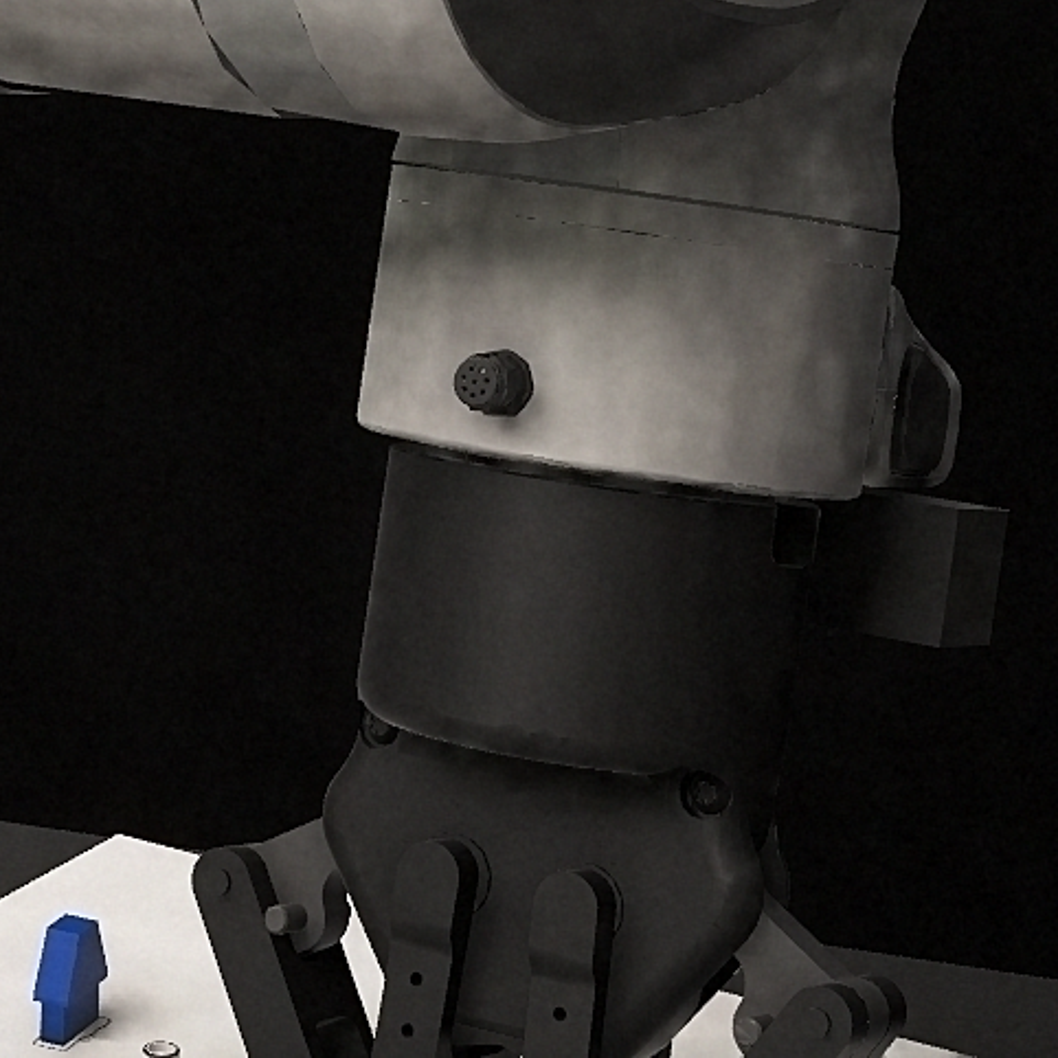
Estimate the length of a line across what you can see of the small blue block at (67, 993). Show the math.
Real span ≈ 3.0 cm
Opposite edges: (57, 1044), (83, 917)
Span in pixels = √((83 - 57)² + (1044 - 917)²) = 130 px
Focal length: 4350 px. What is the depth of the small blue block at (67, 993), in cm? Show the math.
Distance from the camera = focal length × real span / span in pixels = 4350 × 3.0 / 130 = 100.4 cm
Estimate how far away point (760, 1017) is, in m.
0.723
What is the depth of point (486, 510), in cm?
72.3
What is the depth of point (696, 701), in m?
0.720
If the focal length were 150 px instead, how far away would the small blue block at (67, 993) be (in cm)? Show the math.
Distance from the camera = focal length × real span / span in pixels = 150 × 3.0 / 130 = 3.5 cm
